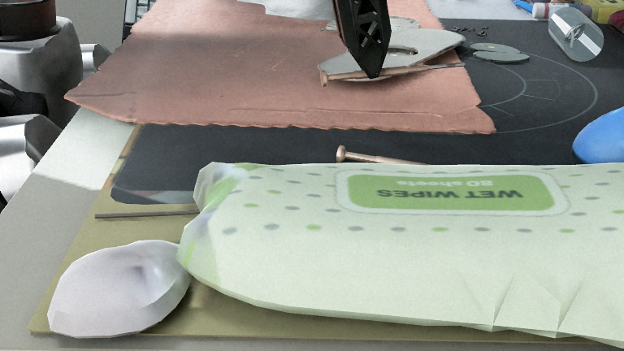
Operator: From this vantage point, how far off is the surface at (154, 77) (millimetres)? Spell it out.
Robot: six hundred seventy-six millimetres
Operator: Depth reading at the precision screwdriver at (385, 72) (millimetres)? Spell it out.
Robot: five hundred fifty-five millimetres
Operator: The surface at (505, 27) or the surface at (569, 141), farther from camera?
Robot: the surface at (505, 27)
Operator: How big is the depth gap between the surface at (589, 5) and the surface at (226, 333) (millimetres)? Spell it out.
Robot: five hundred sixty-three millimetres
